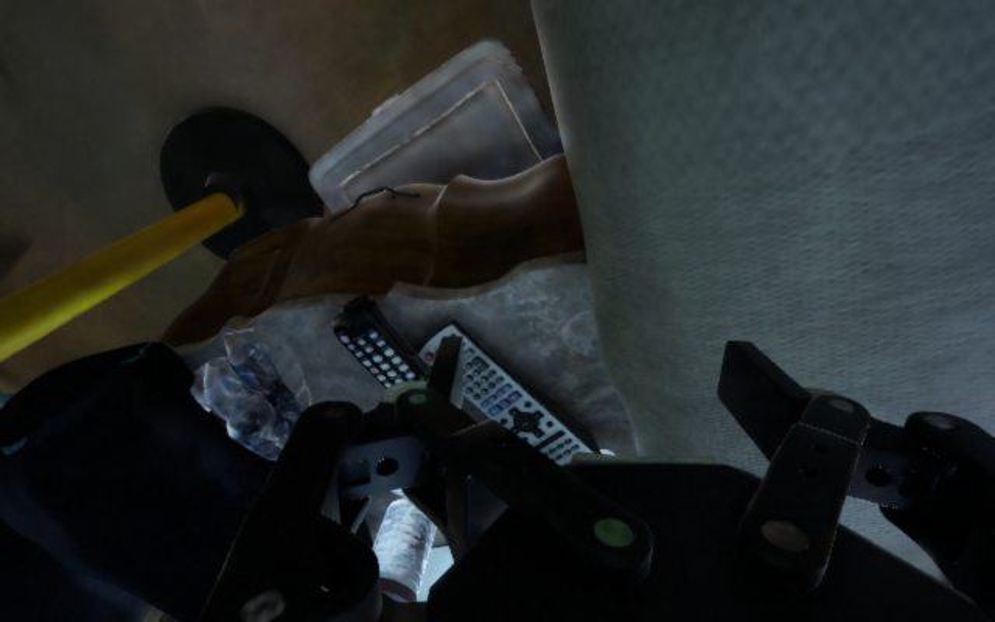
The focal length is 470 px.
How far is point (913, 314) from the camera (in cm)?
18.4
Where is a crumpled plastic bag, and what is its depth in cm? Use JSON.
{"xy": [260, 356], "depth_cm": 41.1}
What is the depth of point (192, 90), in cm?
91.0
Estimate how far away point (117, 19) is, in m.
0.858
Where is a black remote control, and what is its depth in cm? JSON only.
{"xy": [375, 355], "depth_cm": 40.5}
